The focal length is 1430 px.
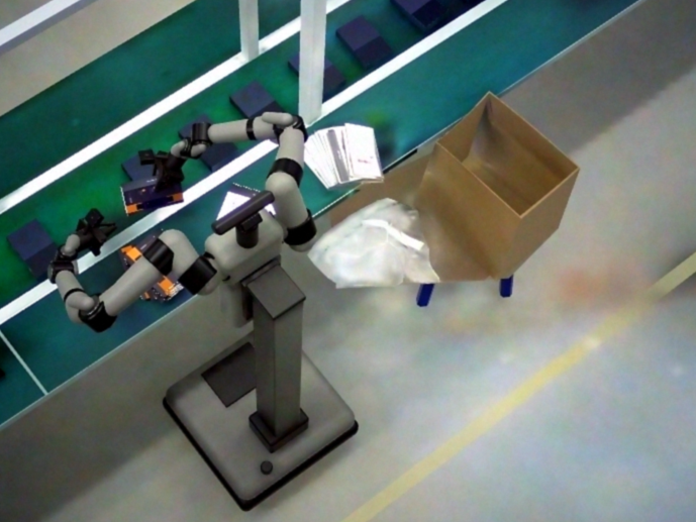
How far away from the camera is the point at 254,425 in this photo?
182.40 inches

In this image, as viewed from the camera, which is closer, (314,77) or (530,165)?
(314,77)

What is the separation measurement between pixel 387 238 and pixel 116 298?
1211 mm

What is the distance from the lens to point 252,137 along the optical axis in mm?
4012

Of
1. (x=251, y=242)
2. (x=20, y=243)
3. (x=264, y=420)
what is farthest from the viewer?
(x=264, y=420)

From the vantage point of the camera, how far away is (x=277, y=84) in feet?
15.196

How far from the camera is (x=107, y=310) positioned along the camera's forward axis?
3702 mm

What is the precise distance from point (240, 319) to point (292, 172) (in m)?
0.504

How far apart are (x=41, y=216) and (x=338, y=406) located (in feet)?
3.815

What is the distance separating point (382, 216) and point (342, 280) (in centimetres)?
24.6

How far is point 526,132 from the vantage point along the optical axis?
4.558 metres

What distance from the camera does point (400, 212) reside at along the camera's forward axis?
185.74 inches

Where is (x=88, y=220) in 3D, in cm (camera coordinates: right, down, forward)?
(-72.8, -11.3, 400.9)

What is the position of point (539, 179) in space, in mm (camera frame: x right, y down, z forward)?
(628, -268, 4682)

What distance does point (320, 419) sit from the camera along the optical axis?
473.4cm

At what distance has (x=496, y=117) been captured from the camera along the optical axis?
4.629 metres

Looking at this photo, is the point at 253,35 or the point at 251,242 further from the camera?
the point at 253,35
